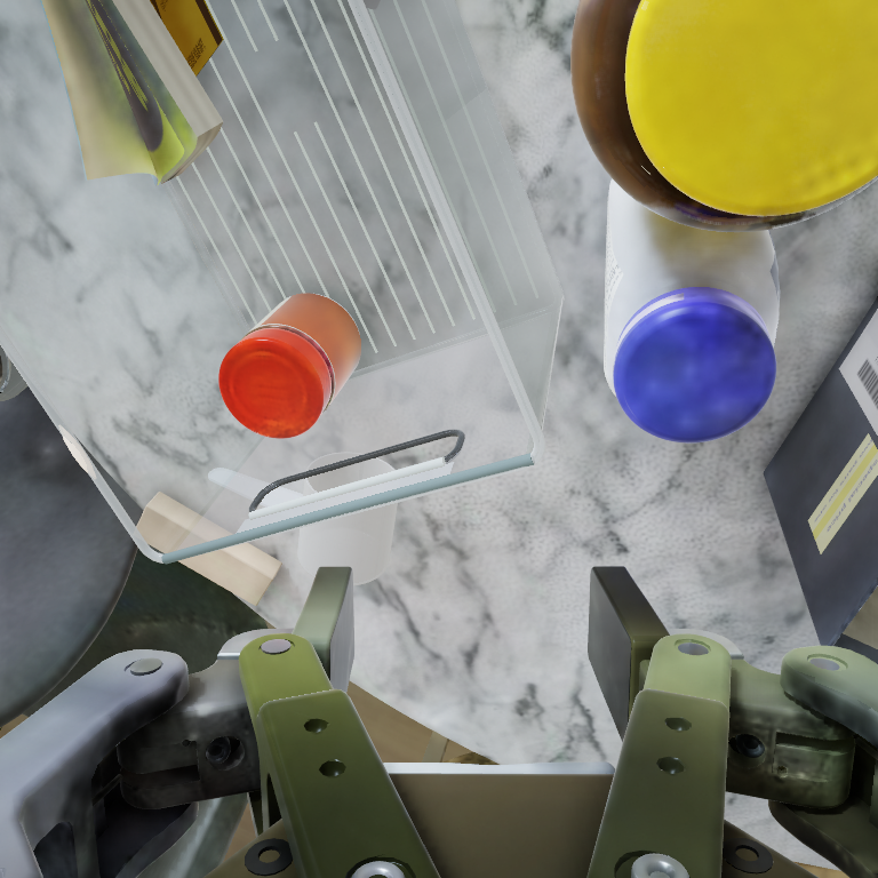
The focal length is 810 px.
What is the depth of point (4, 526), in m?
0.693
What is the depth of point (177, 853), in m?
0.770
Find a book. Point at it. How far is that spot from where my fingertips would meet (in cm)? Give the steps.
Where the fingertips would meet: pixel (471, 604), depth ≈ 17.6 cm
Book: pixel (143, 70), depth ≈ 21.1 cm
Forward = object depth - fingertip depth = 21.1 - 17.6 = 3.5 cm
Right of the fingertips ≈ -8.4 cm
Down from the fingertips ≈ -13.2 cm
Total distance = sqrt(forward^2 + right^2 + down^2) = sqrt(3.5^2 + (-8.4)^2 + (-13.2)^2) = 16.0 cm
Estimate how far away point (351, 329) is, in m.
0.352
